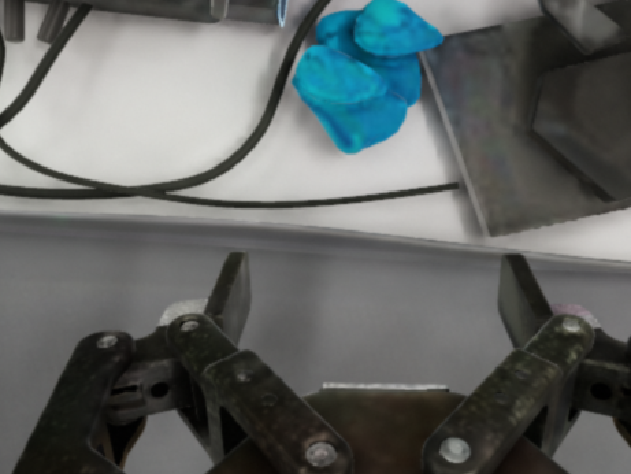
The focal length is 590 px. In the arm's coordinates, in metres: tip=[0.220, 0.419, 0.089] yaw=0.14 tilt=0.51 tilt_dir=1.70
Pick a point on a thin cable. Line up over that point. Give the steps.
Thin cable: at (211, 203)
Where the gripper would land: (369, 254)
Gap right in the image ≈ -0.080 m
Gap up in the image ≈ 0.026 m
Image right, in the arm's axes = (cos(yaw), sin(yaw)) = (cos(0.14), sin(0.14)) = (0.990, 0.140)
Image up, in the arm's axes = (-sin(yaw), cos(yaw)) = (-0.140, 0.990)
Move = gap right × image right + gap up × image up = -0.080 × (0.990, 0.140) + 0.026 × (-0.140, 0.990) = (-0.083, 0.015) m
Target = tip + move = (0.220, 0.419) + (-0.083, 0.015) = (0.137, 0.434) m
Length of the move = √((-0.083)² + 0.015²) = 0.084 m
Lined up before moving (within 0.02 m)? 0.084 ≥ 0.02, so no
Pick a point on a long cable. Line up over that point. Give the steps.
Long cable: at (285, 74)
Where the gripper would land: (369, 254)
Gap right in the image ≈ -0.043 m
Gap up in the image ≈ 0.092 m
Image right, in the arm's axes = (cos(yaw), sin(yaw)) = (cos(0.14), sin(0.14)) = (0.990, 0.140)
Image up, in the arm's axes = (-sin(yaw), cos(yaw)) = (-0.140, 0.990)
Move = gap right × image right + gap up × image up = -0.043 × (0.990, 0.140) + 0.092 × (-0.140, 0.990) = (-0.055, 0.085) m
Target = tip + move = (0.220, 0.419) + (-0.055, 0.085) = (0.165, 0.504) m
Length of the move = √((-0.055)² + 0.085²) = 0.101 m
Lined up before moving (within 0.02 m)? 0.101 ≥ 0.02, so no
